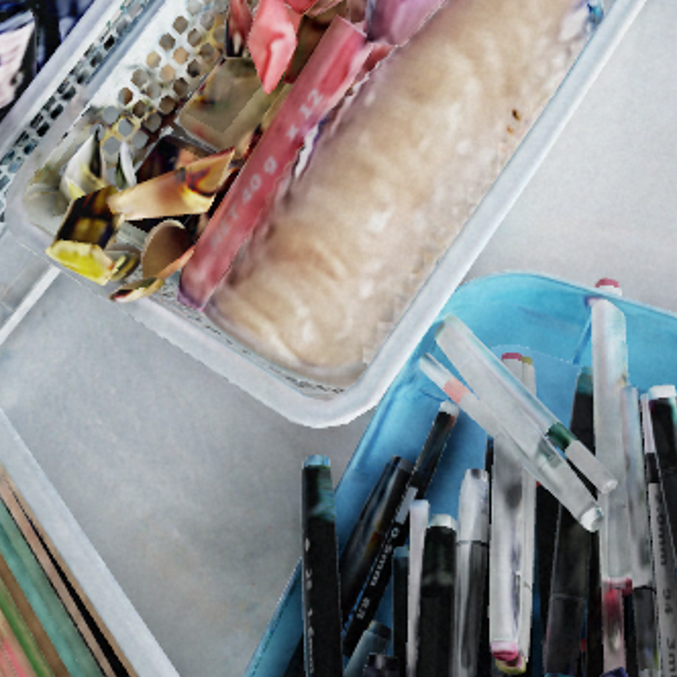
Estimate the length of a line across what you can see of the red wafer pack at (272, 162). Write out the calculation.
Actual size ~ 17.6 cm
Endpoints: (186, 305), (356, 27)
Size in pixels = sqrt((356 - 186)**2 + (305 - 27)**2) = 326 px
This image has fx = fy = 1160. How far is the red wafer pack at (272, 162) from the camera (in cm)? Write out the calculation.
Distance = focal length * actual size / size in pixels = 1160 * 17.6 / 326 = 62.6 cm
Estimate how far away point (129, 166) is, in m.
0.63
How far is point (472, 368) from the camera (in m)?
0.57
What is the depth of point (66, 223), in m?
0.58
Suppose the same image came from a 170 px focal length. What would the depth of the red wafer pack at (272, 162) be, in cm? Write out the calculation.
Distance = focal length * actual size / size in pixels = 170 * 17.6 / 326 = 9.2 cm
